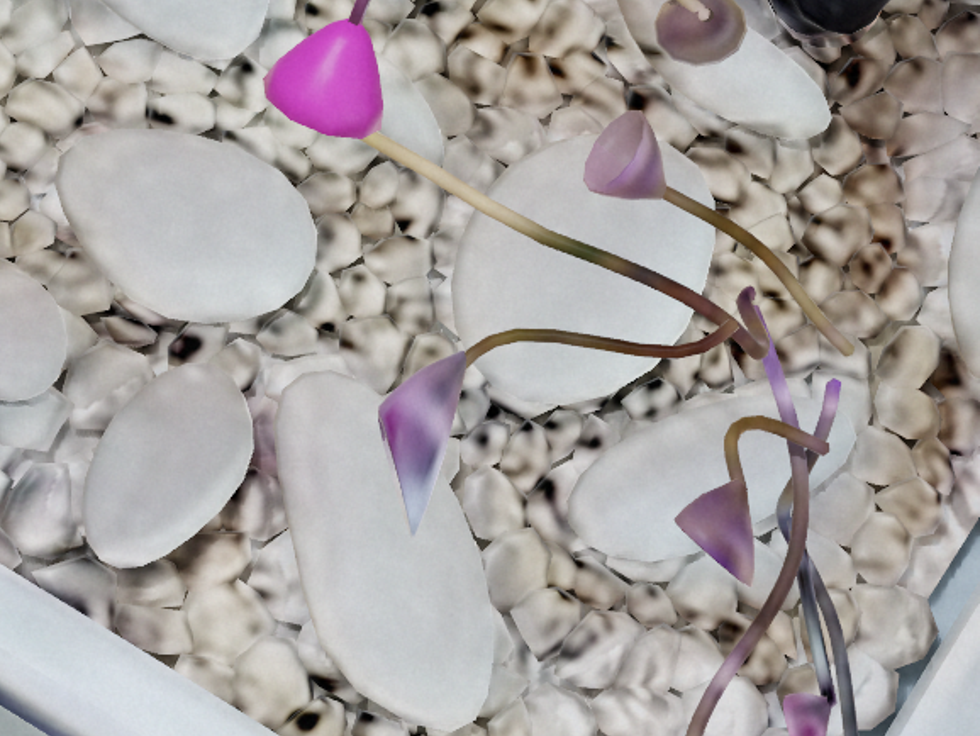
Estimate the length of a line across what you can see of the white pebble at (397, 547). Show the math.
Real span ≈ 1.8 cm
Opposite edges: (298, 569), (471, 532)
Apparent span = √((471 - 298)² + (569 - 532)²) = 177 px
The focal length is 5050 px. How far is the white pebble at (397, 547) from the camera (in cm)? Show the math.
Depth = focal length · real span / apparent span = 5050 · 1.8 / 177 = 51.4 cm
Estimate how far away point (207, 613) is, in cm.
50.7
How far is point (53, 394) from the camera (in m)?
0.519
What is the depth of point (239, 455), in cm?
50.8
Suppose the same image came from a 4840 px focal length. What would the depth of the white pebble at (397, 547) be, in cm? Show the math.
Depth = focal length · real span / apparent span = 4840 · 1.8 / 177 = 49.2 cm
